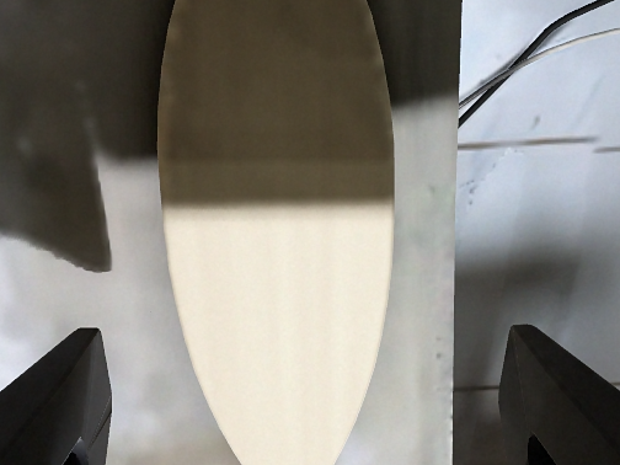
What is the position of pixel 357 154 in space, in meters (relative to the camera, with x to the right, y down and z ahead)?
(0.006, -0.010, 0.114)

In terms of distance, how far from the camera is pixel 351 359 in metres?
0.13

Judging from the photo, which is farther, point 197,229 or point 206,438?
point 206,438

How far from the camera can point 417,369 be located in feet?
0.51

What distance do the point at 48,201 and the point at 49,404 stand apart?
0.04 metres

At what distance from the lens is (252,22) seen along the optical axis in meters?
0.10

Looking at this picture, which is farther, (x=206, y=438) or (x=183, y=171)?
(x=206, y=438)

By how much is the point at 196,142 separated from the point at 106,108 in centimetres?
1.4

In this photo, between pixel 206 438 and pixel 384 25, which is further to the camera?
pixel 206 438

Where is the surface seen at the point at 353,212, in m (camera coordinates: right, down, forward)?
(0.006, -0.003, 0.119)

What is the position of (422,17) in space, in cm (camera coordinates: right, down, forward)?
(1.5, -2.9, 11.8)

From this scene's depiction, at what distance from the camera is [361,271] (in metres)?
0.12

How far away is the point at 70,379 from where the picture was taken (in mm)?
98

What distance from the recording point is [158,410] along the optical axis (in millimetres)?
146

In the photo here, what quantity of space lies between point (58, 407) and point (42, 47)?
46 mm

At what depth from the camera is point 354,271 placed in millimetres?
124

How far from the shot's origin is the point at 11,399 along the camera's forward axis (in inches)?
3.53

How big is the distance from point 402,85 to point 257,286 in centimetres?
3.6

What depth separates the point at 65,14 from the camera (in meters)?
0.11

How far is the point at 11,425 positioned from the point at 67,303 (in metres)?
0.05
